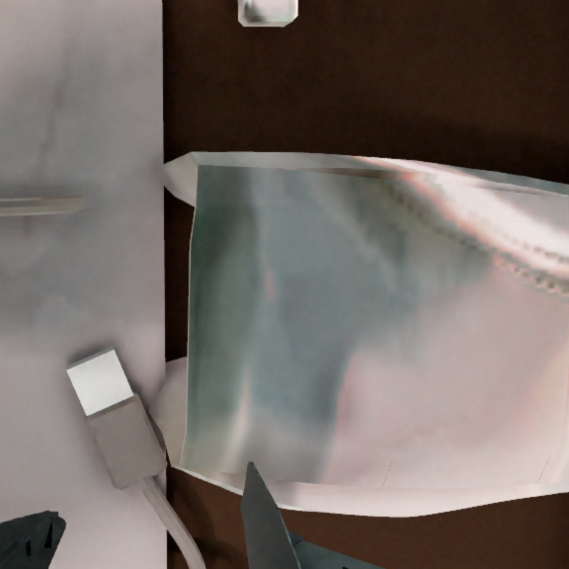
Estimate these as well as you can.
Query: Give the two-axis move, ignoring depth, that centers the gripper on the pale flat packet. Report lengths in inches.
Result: right by 1.8 / up by 0.7
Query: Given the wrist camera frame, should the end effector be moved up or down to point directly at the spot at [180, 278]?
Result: up
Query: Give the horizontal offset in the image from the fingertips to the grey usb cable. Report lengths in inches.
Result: left by 0.4
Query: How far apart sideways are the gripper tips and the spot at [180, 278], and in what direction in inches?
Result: right by 0.3
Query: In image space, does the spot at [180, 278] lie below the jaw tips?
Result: no
